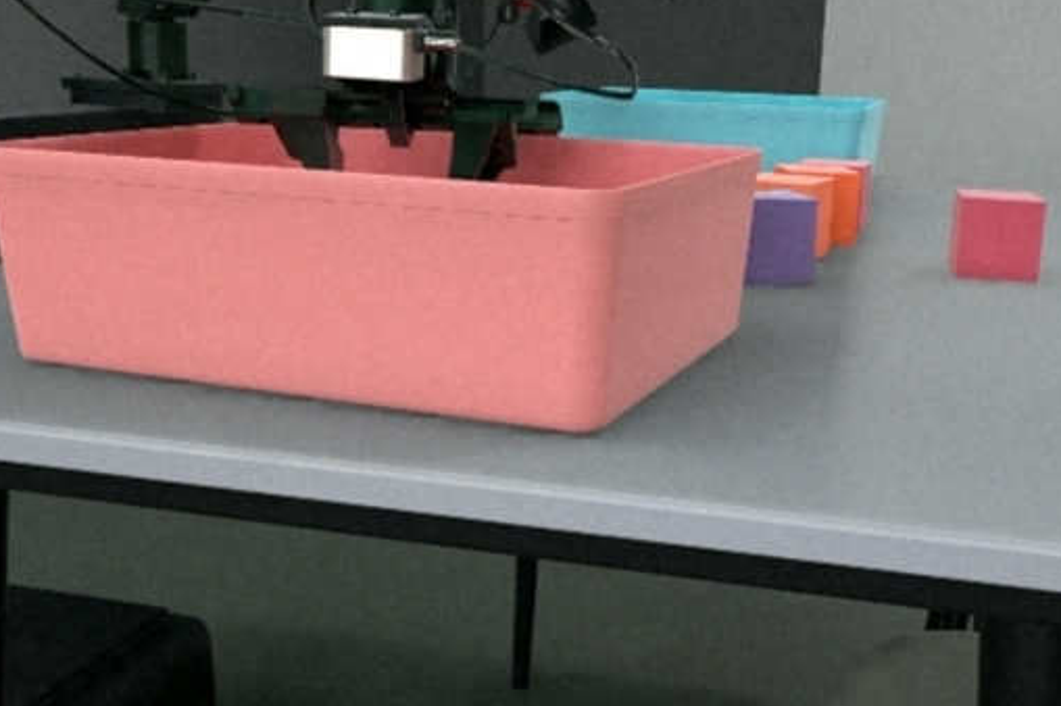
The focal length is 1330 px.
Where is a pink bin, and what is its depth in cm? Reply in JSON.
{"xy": [251, 282], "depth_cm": 58.6}
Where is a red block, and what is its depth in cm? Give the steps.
Pixel: (976, 244)
Edges: (950, 232), (1041, 238)
Size in the image = √((1041 − 950)² + (238 − 232)²) = 91 px
Actual size ≈ 6.6 cm
Distance = focal length × actual size / size in the image = 1330 × 6.6 / 91 = 96.5 cm
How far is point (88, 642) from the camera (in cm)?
144.1
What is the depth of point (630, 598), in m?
2.245
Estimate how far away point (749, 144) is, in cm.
127.3
